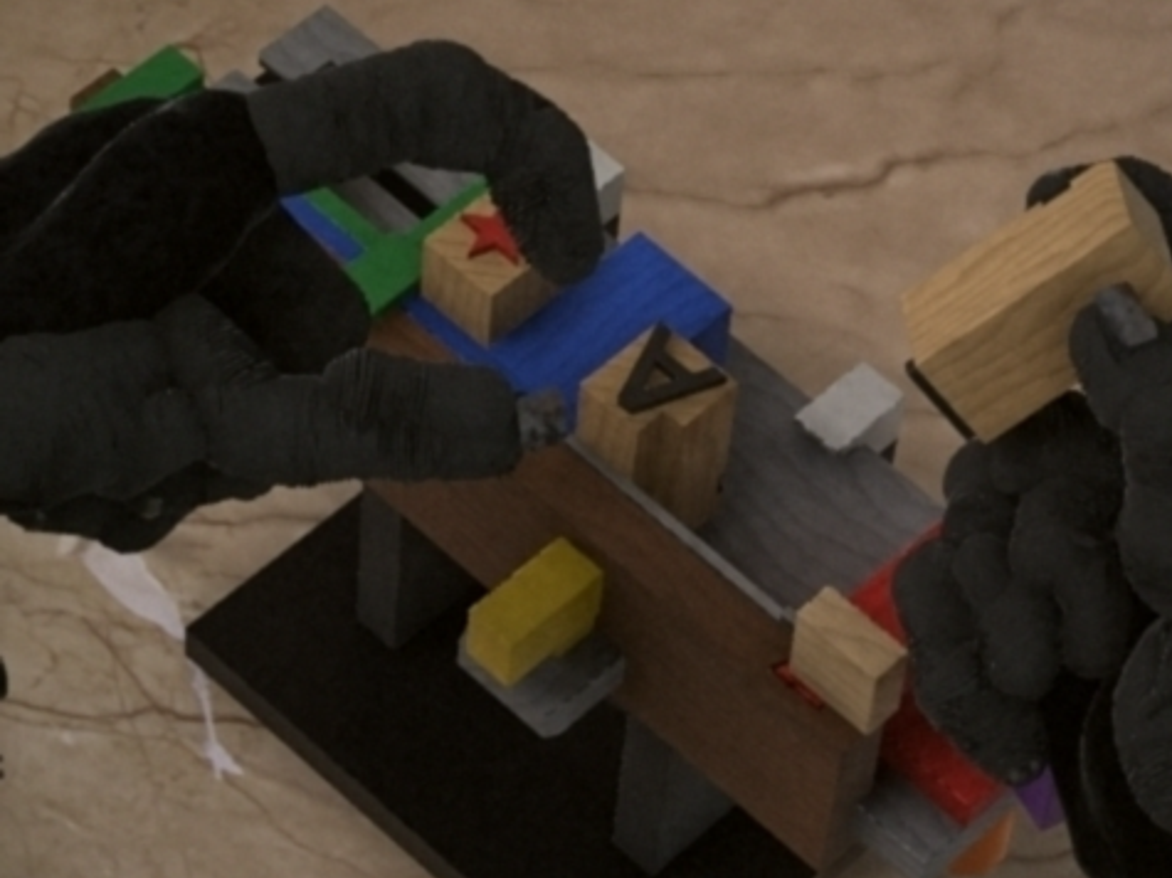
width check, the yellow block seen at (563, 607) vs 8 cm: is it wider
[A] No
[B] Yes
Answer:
A
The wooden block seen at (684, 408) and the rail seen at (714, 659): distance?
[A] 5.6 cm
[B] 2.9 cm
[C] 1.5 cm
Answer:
A
